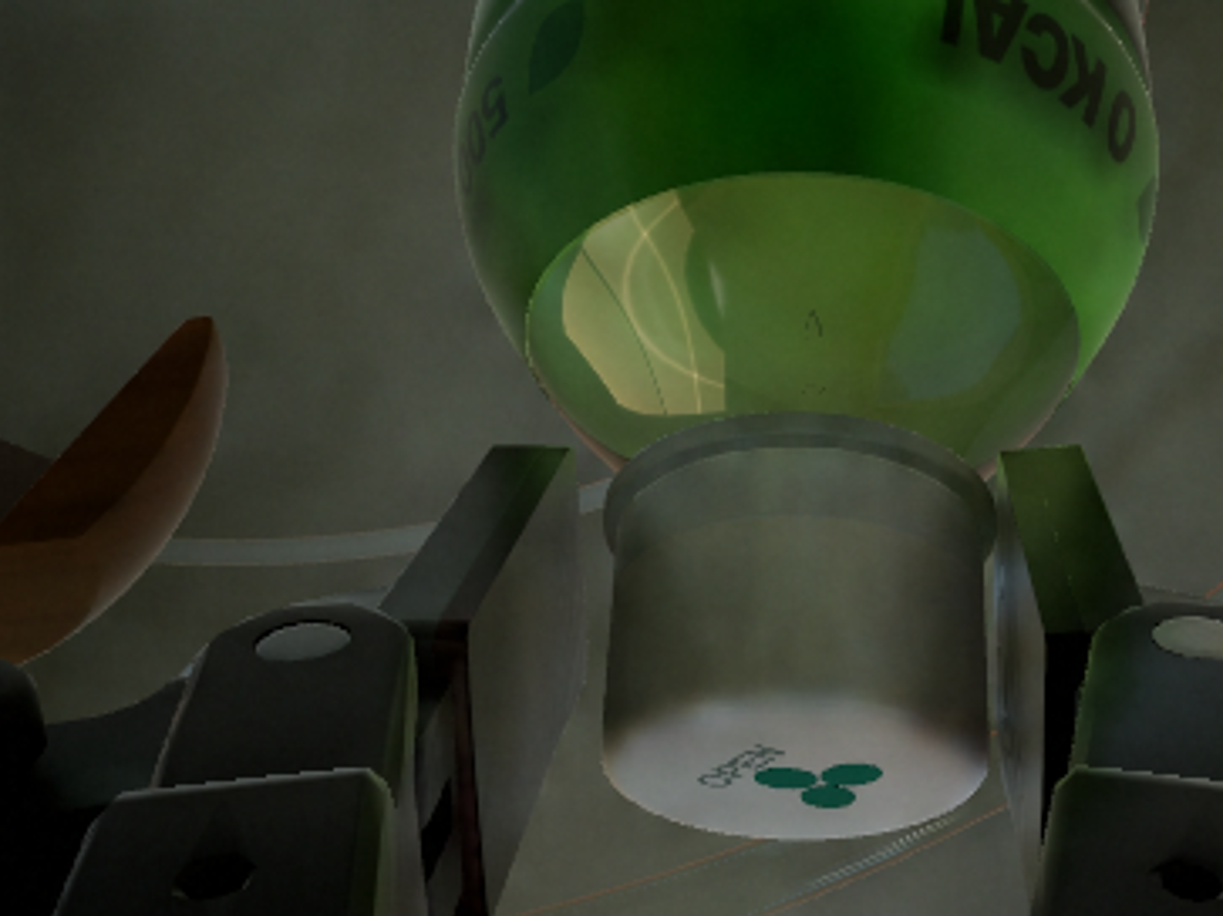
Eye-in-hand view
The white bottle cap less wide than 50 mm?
yes
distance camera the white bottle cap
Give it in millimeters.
112 mm
